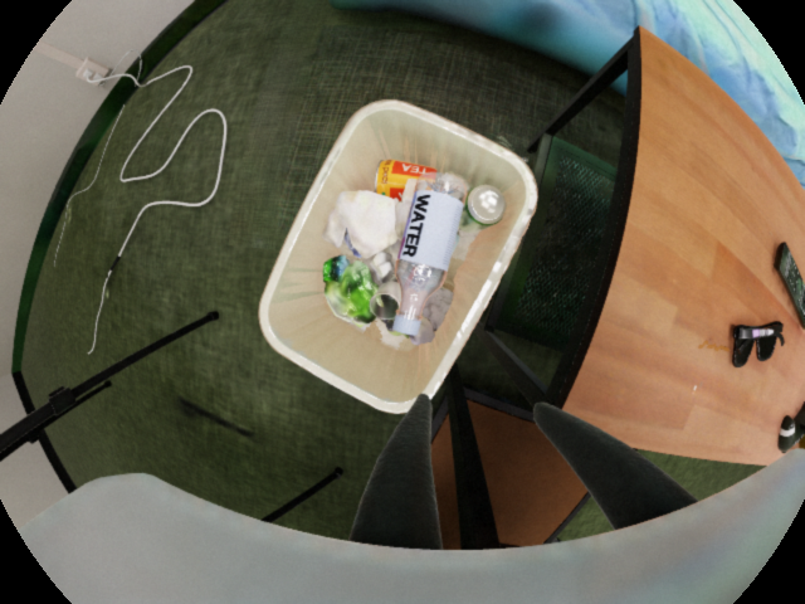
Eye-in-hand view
the bottle at x=418, y=271 relative offset (hand frame): left: 3.9 cm, up: 7.9 cm, forward: 20.2 cm
the crumpled green trash at x=359, y=290 in-plane gripper correction: left: 12.0 cm, up: 5.7 cm
fingertips to the can at x=478, y=210: 27.5 cm
